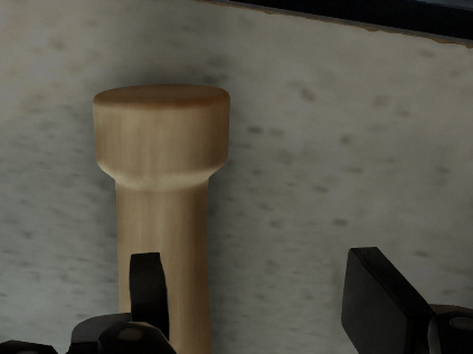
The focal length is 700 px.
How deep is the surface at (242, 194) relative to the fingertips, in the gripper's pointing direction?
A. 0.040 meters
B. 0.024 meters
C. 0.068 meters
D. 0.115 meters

C. 0.068 meters

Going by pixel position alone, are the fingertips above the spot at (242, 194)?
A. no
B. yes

A. no

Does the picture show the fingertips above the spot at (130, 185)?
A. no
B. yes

A. no

